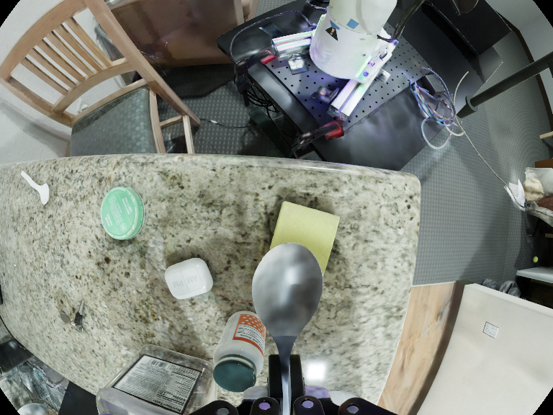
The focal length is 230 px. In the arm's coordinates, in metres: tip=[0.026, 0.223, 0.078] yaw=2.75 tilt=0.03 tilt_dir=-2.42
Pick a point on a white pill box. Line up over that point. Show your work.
White pill box: at (178, 281)
Going straight down, the gripper lands at: (278, 294)
Error right in the image ~ -0.120 m
Error up in the image ~ 0.012 m
Image right, in the arm's axes = (cos(yaw), sin(yaw)) = (cos(2.75), sin(2.75)) = (-0.924, 0.382)
Image up, in the arm's axes = (-sin(yaw), cos(yaw)) = (-0.382, -0.924)
Move = error right * image right + error up * image up = -0.120 * (-0.924, 0.382) + 0.012 * (-0.382, -0.924) = (0.106, -0.057) m
New position = tip + move = (0.026, 0.223) + (0.106, -0.057) = (0.132, 0.166) m
Length of the move = sqrt(0.106**2 + (-0.057)**2) = 0.120 m
Lined up already (within 0.02 m)? 0.120 >= 0.02, so no
